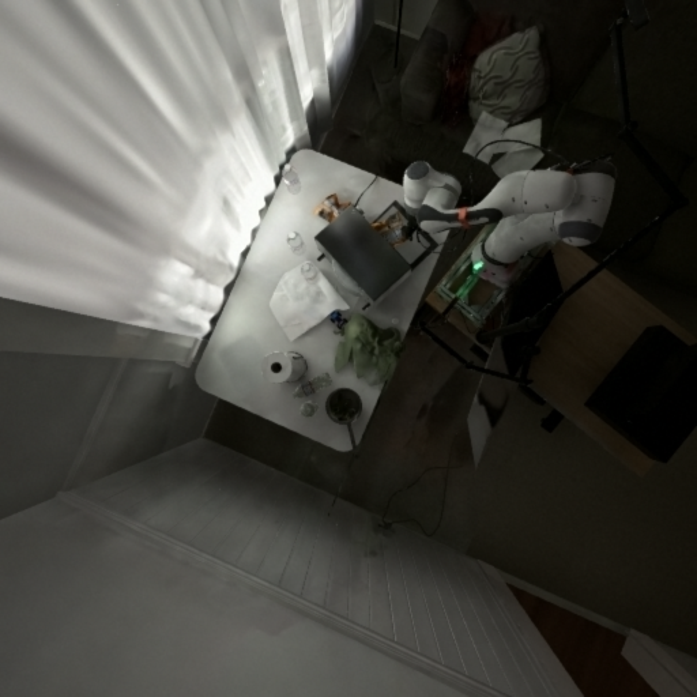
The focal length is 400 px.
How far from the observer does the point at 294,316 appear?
1791 millimetres

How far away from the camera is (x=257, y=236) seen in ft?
5.999

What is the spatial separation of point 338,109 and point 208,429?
7.278ft

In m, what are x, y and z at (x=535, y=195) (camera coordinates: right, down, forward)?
(0.480, -0.393, 1.034)

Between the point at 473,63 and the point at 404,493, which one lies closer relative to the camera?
the point at 473,63

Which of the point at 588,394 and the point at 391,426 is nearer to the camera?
the point at 588,394

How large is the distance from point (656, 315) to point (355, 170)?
4.800 ft

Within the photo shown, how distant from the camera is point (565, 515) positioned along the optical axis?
2432mm

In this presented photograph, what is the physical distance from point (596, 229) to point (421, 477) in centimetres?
181.9

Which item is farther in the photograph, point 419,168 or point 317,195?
point 317,195

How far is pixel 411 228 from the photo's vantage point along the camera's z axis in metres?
1.471

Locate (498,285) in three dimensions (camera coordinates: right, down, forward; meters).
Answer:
(0.637, -0.268, 1.708)

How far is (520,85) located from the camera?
6.552ft

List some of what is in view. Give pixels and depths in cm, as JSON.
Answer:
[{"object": "white sheet", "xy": [298, 317], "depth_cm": 178.9}, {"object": "paper towel roll", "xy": [268, 366], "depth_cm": 150.4}, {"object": "saucepan", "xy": [346, 395], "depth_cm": 177.1}, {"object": "oven", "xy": [365, 267], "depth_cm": 159.5}, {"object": "green cloth", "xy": [361, 332], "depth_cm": 173.0}]

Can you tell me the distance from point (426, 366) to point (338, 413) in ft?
3.168

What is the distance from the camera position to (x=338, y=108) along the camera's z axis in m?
2.624

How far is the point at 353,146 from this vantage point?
2606 mm

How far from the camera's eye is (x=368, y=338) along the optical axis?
1736 mm
